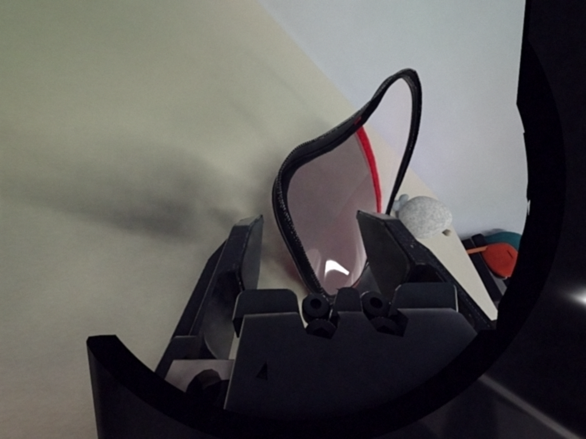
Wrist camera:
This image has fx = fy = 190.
Guess how far point (261, 162) is from the lens. Report lengths in cm.
Answer:
approximately 18.6 centimetres
For this photo, is point (282, 52) or point (44, 147) closer to the camera?
Answer:
point (44, 147)
Looking at this photo, what's the depth of point (367, 96), in cm?
Answer:
approximately 60.1 centimetres
Point (392, 19) and point (191, 180): which of them is farther from the lens?
Answer:
point (392, 19)
how far away is point (117, 131) from the camera in this shot
Report lengths in cm.
Answer:
approximately 11.3 centimetres
How distant is point (261, 162) from point (117, 131), in cm?
Answer:
approximately 10.4 centimetres
